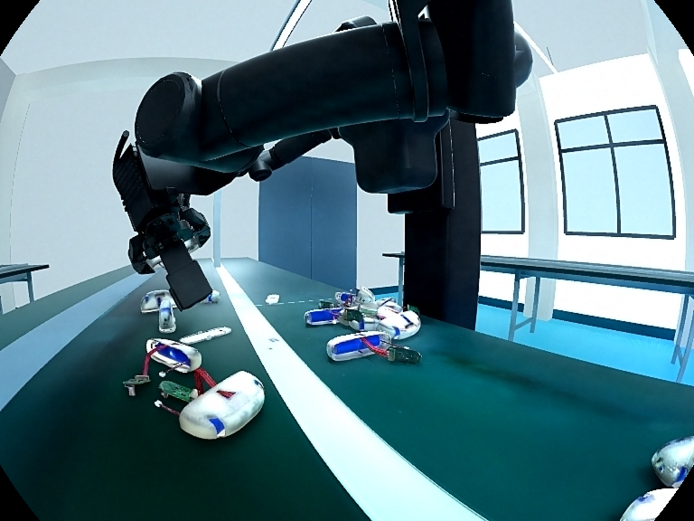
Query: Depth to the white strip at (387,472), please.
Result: Around 15.2 cm.
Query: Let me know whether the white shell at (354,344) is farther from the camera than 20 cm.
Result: Yes.
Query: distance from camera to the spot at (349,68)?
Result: 14.3 cm or so.
